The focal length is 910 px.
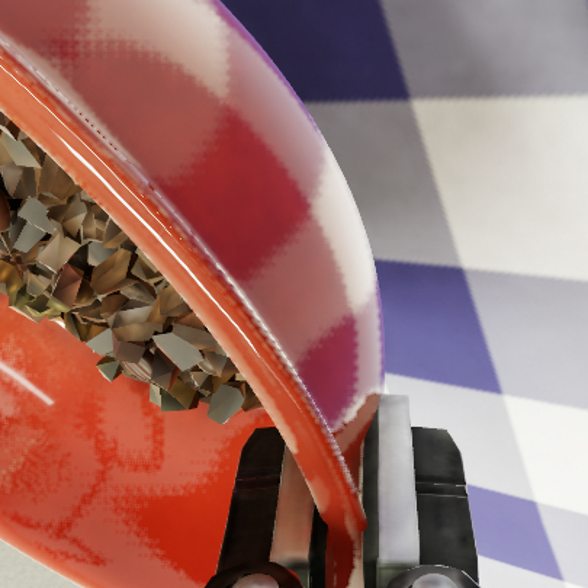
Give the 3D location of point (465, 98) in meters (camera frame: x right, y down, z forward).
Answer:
(0.033, -0.037, 0.173)

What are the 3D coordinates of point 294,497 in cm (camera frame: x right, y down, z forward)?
(0.0, 2.6, 11.5)

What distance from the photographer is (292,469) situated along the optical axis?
0.120 meters

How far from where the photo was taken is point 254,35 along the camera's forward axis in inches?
7.71

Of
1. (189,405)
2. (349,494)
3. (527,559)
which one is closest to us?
(349,494)

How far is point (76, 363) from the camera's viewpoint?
222 millimetres

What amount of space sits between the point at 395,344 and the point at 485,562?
0.105 metres

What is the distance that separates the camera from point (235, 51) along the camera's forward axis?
0.378 ft

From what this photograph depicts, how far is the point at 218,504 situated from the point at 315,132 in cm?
9.9

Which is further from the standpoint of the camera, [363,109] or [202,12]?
[363,109]

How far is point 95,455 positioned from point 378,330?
4.28 inches

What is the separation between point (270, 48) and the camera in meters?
0.195

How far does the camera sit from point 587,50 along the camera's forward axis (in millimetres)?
151

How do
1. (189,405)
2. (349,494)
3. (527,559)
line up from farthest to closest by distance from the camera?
(527,559), (189,405), (349,494)

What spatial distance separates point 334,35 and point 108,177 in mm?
109

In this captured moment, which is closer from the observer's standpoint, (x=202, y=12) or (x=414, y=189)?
(x=202, y=12)

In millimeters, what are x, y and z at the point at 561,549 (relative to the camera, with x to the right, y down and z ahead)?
(82, 78, 266)

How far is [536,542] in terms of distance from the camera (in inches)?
10.71

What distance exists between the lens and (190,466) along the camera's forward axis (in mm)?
205

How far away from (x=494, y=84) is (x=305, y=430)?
9.5 centimetres

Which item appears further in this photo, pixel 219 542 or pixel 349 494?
pixel 219 542

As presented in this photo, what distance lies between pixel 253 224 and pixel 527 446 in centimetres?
16.1

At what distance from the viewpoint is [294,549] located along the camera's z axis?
0.107m
